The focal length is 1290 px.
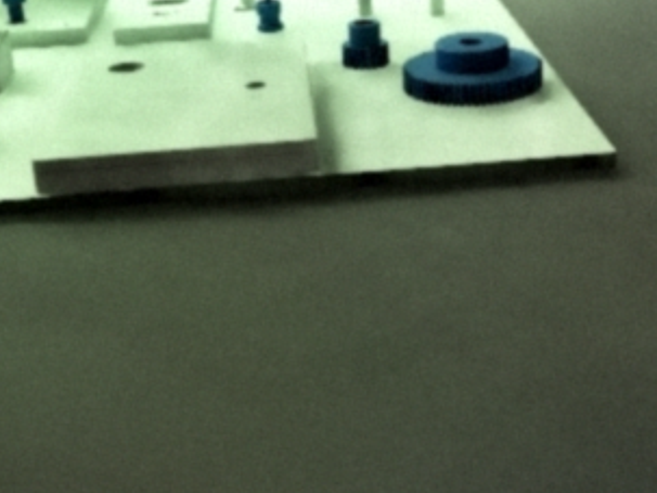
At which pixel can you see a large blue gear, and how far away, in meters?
[482,79], 0.543 meters

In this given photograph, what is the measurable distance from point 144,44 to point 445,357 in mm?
361

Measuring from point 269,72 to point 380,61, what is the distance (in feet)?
0.218

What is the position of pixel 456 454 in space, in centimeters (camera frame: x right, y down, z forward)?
(3.2, 5.1, 31.7)

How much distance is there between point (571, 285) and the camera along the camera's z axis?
400 mm

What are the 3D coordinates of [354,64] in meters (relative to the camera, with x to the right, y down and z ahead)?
(0.012, -0.085, 0.600)

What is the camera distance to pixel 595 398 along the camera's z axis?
1.108 ft

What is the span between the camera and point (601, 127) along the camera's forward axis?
0.532 metres

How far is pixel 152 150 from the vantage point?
47.3 centimetres

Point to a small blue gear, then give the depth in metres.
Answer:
(365, 53), 0.597 metres

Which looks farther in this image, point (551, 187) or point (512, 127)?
point (512, 127)

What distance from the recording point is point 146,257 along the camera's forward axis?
43.8cm

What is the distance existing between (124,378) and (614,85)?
0.309 meters

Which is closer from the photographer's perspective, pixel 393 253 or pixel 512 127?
pixel 393 253

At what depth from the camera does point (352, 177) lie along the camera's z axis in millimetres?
478

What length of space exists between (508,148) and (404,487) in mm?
213

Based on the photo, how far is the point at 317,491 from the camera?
30.6 cm

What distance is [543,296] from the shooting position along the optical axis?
39.4 centimetres

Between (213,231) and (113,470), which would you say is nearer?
(113,470)
